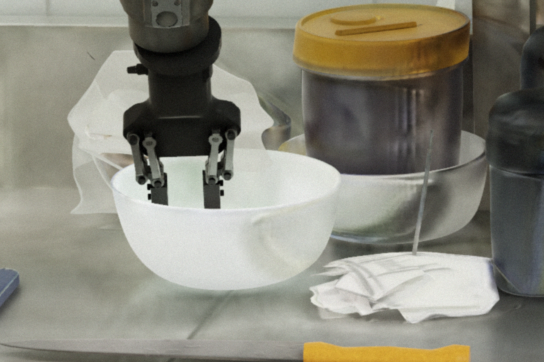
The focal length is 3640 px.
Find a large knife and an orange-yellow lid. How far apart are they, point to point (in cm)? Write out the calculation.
Large knife: pixel (314, 353), depth ≈ 270.4 cm
Orange-yellow lid: pixel (346, 41), depth ≈ 296.5 cm
Offset across the image ≈ 25.7 cm
Depth offset = 296.5 - 270.4 = 26.1 cm
Distance = sqrt(offset across the image^2 + depth offset^2) = sqrt(25.7^2 + 26.1^2) = 36.6 cm
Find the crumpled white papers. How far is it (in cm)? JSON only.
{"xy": [428, 298], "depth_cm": 282.9}
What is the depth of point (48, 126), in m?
3.228
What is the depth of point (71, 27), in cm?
319.5
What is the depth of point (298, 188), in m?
3.005
